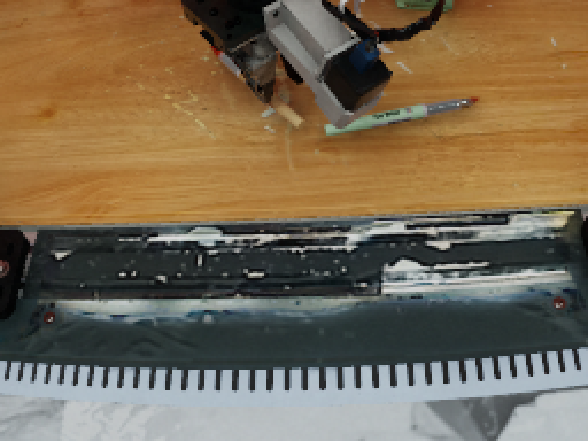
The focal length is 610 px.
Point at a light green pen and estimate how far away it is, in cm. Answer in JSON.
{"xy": [421, 113], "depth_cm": 47.1}
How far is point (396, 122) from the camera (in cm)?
47.2
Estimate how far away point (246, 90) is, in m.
0.503
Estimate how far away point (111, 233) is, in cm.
42.7
